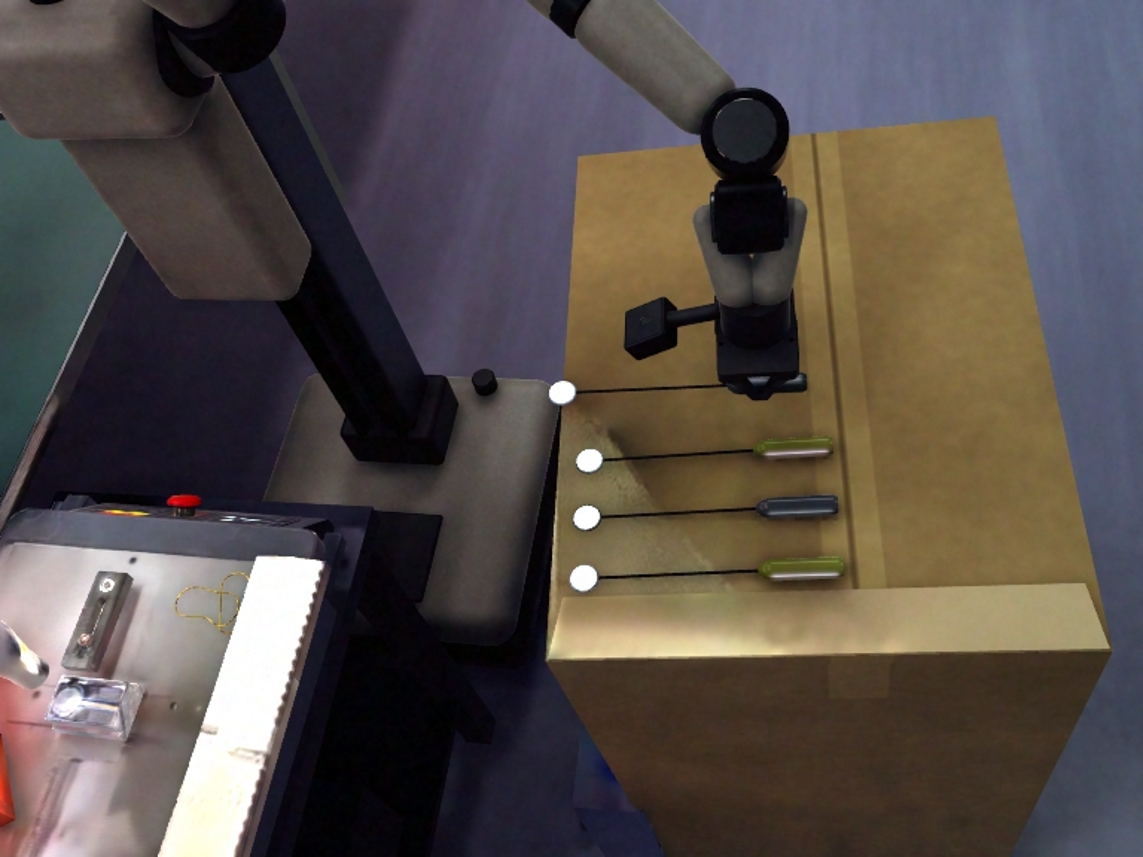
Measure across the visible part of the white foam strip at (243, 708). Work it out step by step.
Real size ≈ 7.6 cm
Endpoints: (211, 698), (287, 723)
Size in pixels = √((287 - 211)² + (723 - 698)²) = 80 px
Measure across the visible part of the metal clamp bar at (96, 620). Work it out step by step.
Real size ≈ 10.1 cm
Endpoints: (77, 670), (116, 572)
Size in pixels = √((116 - 77)² + (670 - 572)²) = 105 px
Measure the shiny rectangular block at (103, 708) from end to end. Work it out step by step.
Real size ≈ 7.8 cm
Endpoints: (50, 702), (136, 712)
Size in pixels = √((136 - 50)² + (712 - 702)²) = 87 px
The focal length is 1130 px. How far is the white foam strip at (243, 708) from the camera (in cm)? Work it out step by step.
Distance = focal length · real size / size in pixels = 1130 · 7.6 / 80 = 107.3 cm
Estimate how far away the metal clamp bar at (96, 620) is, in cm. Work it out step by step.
Distance = focal length · real size / size in pixels = 1130 · 10.1 / 105 = 108.7 cm
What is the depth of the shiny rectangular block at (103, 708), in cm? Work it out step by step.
Distance = focal length · real size / size in pixels = 1130 · 7.8 / 87 = 101.3 cm
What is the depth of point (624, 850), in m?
1.526
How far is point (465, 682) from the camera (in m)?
1.637
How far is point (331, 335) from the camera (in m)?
1.586
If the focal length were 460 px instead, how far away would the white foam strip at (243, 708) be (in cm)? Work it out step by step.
Distance = focal length · real size / size in pixels = 460 · 7.6 / 80 = 43.7 cm
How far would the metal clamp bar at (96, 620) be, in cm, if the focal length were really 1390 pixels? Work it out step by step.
Distance = focal length · real size / size in pixels = 1390 · 10.1 / 105 = 133.7 cm
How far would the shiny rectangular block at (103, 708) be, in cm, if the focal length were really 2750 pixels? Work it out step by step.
Distance = focal length · real size / size in pixels = 2750 · 7.8 / 87 = 246.6 cm
